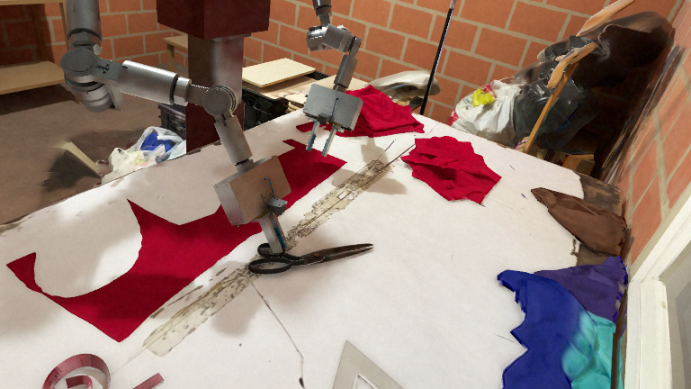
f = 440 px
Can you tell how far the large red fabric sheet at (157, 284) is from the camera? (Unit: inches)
29.9

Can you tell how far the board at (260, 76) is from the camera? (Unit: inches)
90.8

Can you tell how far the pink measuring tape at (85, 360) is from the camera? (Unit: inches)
24.2

